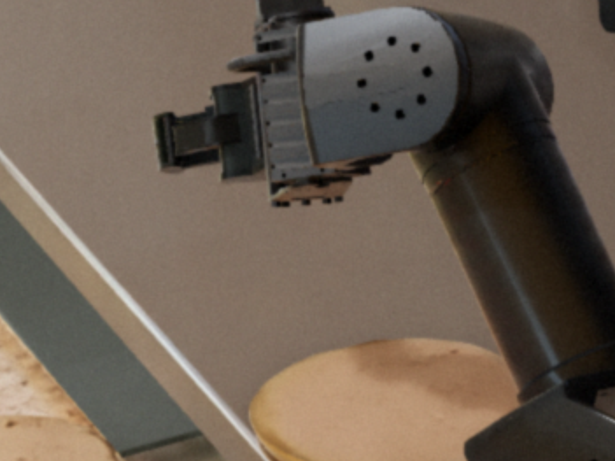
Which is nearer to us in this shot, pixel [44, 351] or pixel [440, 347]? pixel [440, 347]
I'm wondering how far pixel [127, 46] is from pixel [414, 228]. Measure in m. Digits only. 0.35
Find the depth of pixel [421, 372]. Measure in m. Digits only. 2.31
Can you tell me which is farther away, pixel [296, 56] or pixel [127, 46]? pixel [127, 46]
